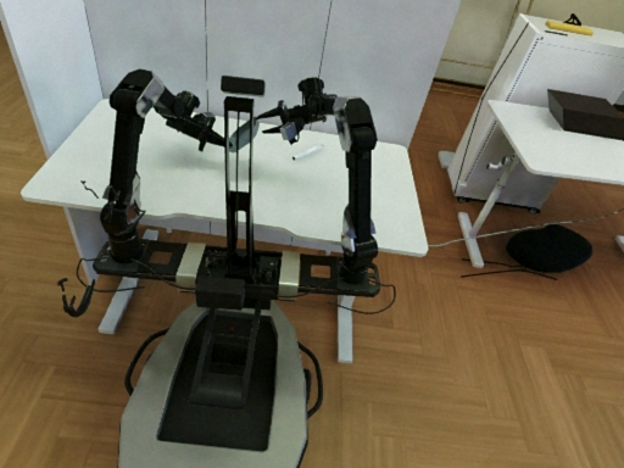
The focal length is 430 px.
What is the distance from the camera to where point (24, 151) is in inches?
94.27

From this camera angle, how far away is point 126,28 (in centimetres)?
145.4

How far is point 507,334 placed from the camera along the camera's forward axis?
1.979 metres

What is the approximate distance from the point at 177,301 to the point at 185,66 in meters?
0.952

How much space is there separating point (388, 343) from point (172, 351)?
905mm

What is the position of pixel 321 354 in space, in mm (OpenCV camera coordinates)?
(38, 495, 1762)

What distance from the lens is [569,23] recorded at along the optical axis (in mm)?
2056

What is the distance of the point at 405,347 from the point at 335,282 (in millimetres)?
774

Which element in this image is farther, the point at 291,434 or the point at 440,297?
the point at 440,297

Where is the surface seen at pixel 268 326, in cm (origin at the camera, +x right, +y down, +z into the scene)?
(-16.1, 34.2, 159.0)

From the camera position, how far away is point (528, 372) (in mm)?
1849

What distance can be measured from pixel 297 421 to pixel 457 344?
2.976ft

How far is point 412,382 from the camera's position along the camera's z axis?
5.686 ft

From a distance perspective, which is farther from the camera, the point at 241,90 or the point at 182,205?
the point at 182,205

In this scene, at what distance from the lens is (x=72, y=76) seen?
1.401m

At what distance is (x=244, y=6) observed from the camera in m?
1.387
